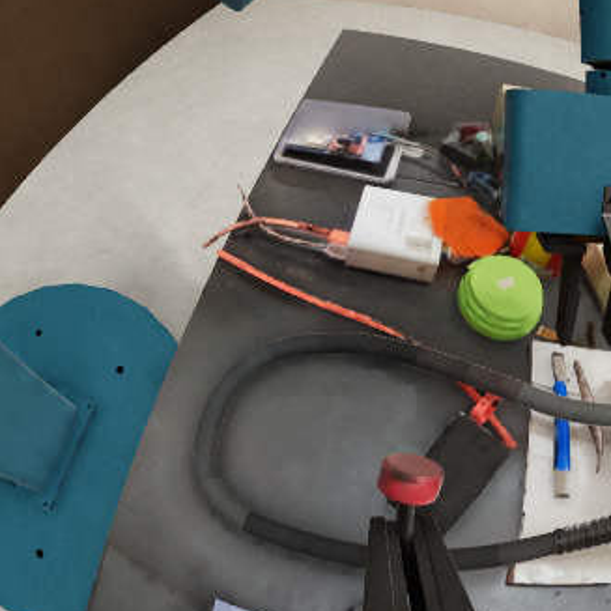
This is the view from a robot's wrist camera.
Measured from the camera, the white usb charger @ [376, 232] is 39.6 cm away.
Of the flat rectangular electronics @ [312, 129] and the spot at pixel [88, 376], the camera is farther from the spot at pixel [88, 376].
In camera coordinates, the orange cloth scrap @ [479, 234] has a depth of 38.6 cm.
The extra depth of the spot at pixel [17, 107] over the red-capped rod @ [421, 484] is 108.8 cm.
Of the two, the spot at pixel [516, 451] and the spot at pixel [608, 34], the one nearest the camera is the spot at pixel [608, 34].
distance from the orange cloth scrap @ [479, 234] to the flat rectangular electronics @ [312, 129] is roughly 25.1 cm
